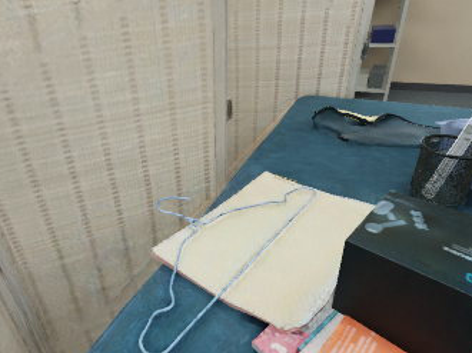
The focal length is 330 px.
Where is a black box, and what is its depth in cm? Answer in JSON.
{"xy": [438, 276], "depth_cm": 23.9}
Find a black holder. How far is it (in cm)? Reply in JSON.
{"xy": [439, 173], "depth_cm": 53.1}
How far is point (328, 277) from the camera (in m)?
0.41
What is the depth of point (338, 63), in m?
1.06
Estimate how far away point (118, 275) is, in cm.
76.9
